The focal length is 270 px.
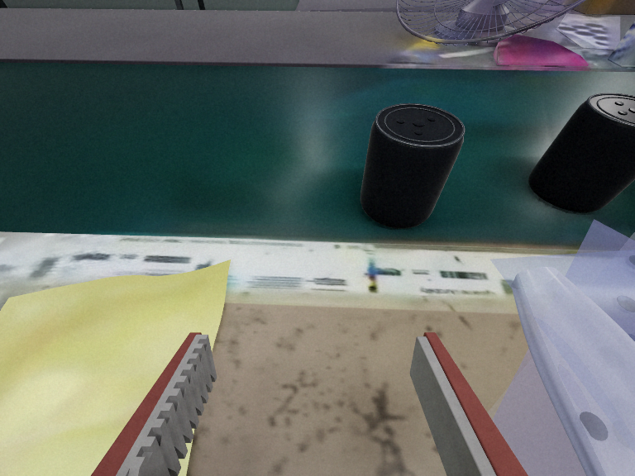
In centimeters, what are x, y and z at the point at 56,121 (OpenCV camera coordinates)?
(-36.7, -16.5, 38.0)

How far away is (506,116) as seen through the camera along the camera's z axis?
0.388 metres

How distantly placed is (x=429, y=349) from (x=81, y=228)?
306 mm

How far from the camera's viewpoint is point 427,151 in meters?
0.186

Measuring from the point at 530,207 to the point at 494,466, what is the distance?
0.285 metres

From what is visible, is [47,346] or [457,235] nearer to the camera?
[47,346]

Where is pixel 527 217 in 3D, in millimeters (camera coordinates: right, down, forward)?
(202, -19, 259)

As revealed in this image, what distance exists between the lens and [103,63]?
1.722 ft

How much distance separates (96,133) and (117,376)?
1.128 ft

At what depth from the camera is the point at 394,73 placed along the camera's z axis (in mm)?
493

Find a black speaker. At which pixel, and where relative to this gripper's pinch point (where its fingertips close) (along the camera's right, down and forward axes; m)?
(433, 145), offset (0.081, -0.104, 0.088)

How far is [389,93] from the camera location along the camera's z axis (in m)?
0.438

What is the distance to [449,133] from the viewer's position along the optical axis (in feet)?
0.645

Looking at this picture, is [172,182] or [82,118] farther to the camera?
[82,118]

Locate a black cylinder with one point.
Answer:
[584, 151]

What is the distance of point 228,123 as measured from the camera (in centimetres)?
37.6

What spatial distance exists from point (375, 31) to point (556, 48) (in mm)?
369

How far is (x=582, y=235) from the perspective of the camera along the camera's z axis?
244 millimetres

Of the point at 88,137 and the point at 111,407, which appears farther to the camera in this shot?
the point at 88,137
